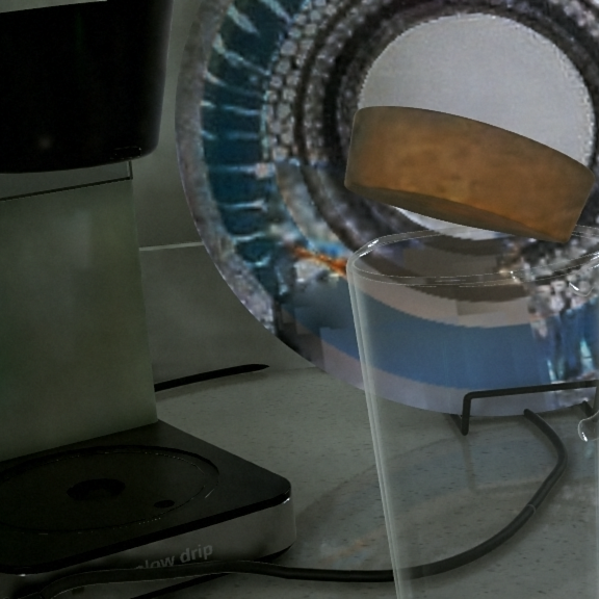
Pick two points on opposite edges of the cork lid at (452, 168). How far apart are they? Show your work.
Real size: about 10.2 cm
Opposite edges: (350, 143), (585, 201)
Apparent size = sqrt((585 - 350)^2 + (201 - 143)^2) = 242 px
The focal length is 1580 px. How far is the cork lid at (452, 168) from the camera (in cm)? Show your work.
Distance from the camera = focal length * real size / apparent size = 1580 * 10.2 / 242 = 66.6 cm
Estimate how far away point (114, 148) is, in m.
0.792
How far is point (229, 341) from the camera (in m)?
1.218
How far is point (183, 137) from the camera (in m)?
1.099
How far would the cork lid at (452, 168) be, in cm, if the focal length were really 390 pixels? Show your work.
Distance from the camera = focal length * real size / apparent size = 390 * 10.2 / 242 = 16.4 cm
